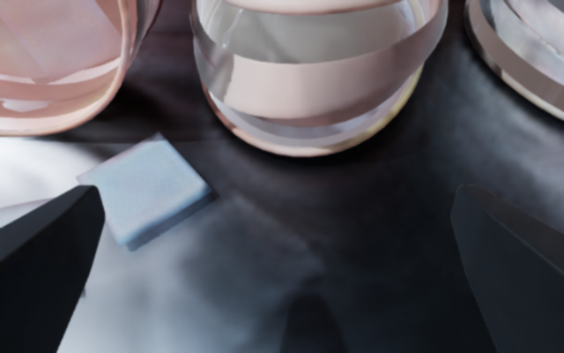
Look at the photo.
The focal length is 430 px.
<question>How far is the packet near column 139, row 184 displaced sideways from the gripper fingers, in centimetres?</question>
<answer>6.2 to the left</answer>
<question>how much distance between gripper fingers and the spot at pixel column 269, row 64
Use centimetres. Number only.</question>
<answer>8.1</answer>
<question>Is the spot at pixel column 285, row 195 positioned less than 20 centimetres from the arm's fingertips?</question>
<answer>yes</answer>
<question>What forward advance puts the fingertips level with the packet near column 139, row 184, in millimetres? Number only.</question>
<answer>73</answer>
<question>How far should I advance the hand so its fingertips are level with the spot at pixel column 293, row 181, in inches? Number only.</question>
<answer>3.1</answer>
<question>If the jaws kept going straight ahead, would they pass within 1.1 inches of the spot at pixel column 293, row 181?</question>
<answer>no</answer>
